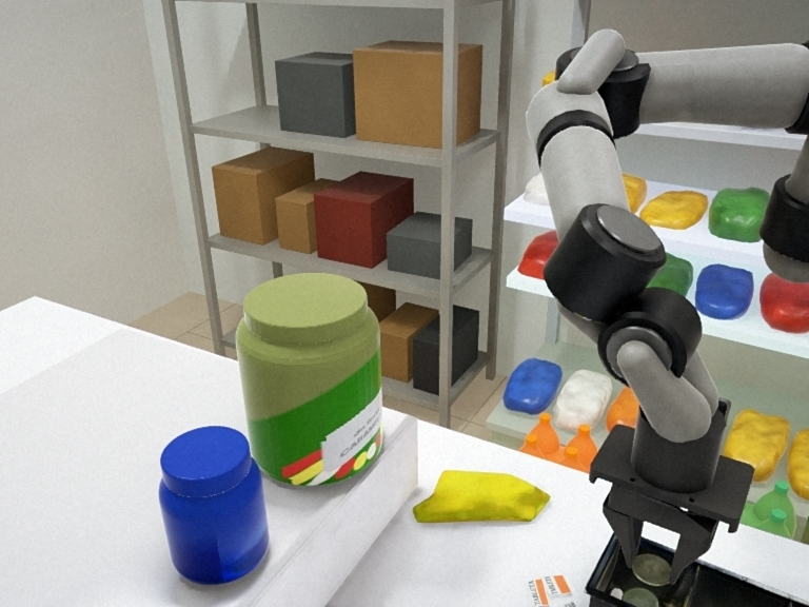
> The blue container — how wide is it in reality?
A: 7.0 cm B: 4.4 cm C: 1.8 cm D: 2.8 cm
A
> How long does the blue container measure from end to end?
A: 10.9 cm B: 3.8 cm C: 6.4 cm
A
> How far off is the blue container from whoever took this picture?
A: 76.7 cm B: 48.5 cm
B
